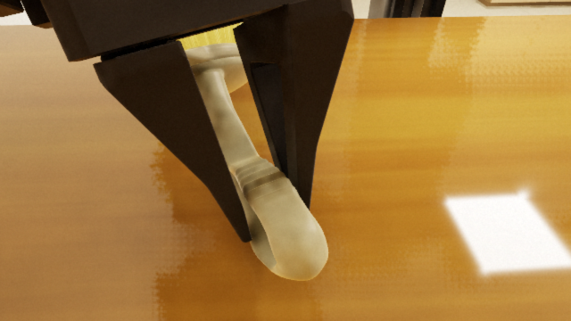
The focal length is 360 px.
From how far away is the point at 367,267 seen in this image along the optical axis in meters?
0.150

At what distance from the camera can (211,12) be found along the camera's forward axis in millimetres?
85

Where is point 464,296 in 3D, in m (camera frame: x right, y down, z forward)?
(0.069, 0.052, 0.140)

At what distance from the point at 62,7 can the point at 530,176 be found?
213 mm

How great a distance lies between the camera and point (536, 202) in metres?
0.177

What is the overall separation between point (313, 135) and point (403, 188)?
88mm

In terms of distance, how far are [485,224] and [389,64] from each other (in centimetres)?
15.8

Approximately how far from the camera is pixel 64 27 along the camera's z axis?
0.250 ft

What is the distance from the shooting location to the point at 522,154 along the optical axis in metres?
0.205

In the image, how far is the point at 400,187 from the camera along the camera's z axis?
18.4 cm

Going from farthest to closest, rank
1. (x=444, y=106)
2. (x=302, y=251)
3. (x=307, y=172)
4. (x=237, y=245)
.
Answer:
(x=444, y=106) → (x=237, y=245) → (x=307, y=172) → (x=302, y=251)

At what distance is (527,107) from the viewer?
0.791ft

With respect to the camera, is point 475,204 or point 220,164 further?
point 475,204

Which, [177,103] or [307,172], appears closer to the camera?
[177,103]

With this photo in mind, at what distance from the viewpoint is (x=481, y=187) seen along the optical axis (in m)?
0.185

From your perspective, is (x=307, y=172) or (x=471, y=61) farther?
(x=471, y=61)

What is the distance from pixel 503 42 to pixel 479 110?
4.93 inches

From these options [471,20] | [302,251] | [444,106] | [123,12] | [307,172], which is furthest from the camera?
[471,20]

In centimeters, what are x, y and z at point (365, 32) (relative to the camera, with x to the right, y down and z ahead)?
(7.3, -11.7, 33.3)

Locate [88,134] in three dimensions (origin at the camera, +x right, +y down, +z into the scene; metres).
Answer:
(-0.116, -0.016, 0.215)

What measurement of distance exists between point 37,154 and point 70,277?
3.57 inches

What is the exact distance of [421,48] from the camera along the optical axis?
1.011 ft

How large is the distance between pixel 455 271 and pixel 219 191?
0.337ft
